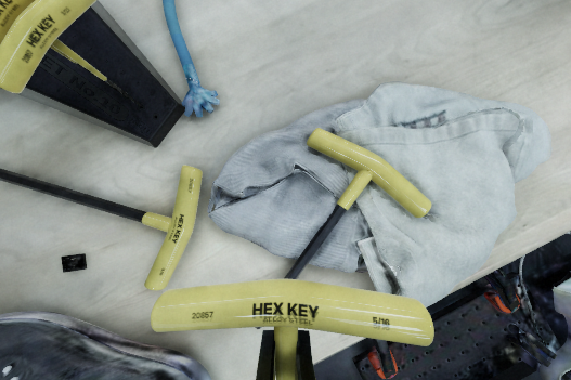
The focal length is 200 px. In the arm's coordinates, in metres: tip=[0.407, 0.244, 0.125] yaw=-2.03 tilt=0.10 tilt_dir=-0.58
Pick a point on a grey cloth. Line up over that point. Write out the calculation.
Grey cloth: pixel (275, 174)
Spot straight below the gripper: (283, 273)
Gap right in the image ≈ -0.008 m
Gap up in the image ≈ 0.103 m
Image right, in the arm's axes = (cos(yaw), sin(yaw)) = (cos(-2.03), sin(-2.03)) = (-0.443, -0.896)
Image up, in the arm's axes = (-sin(yaw), cos(yaw)) = (0.896, -0.443)
Move = gap right × image right + gap up × image up = -0.008 × (-0.443, -0.896) + 0.103 × (0.896, -0.443) = (0.096, -0.038) m
Target = tip + move = (0.407, 0.244) + (0.096, -0.038) = (0.503, 0.206) m
Length of the move = √(0.096² + (-0.038)²) = 0.103 m
Already lined up (within 0.02 m)? 0.103 ≥ 0.02, so no
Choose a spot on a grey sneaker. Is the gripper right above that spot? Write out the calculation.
Grey sneaker: pixel (57, 371)
Spot straight below the gripper: (283, 273)
Gap right in the image ≈ -0.184 m
Gap up in the image ≈ -0.060 m
Image right, in the arm's axes = (cos(yaw), sin(yaw)) = (cos(-2.03), sin(-2.03)) = (-0.443, -0.896)
Image up, in the arm's axes = (-sin(yaw), cos(yaw)) = (0.896, -0.443)
Move = gap right × image right + gap up × image up = -0.184 × (-0.443, -0.896) + (-0.060) × (0.896, -0.443) = (0.028, 0.191) m
Target = tip + move = (0.407, 0.244) + (0.028, 0.191) = (0.435, 0.435) m
Length of the move = √(0.028² + 0.191²) = 0.193 m
Lined up (within 0.02 m)? 0.193 ≥ 0.02, so no
